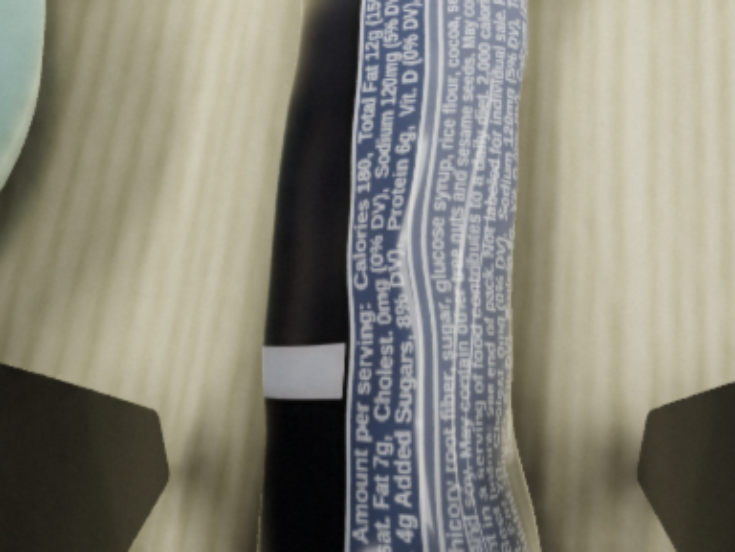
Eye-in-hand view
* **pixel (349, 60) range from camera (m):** 0.074
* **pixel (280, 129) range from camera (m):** 0.094
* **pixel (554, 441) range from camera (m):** 0.078
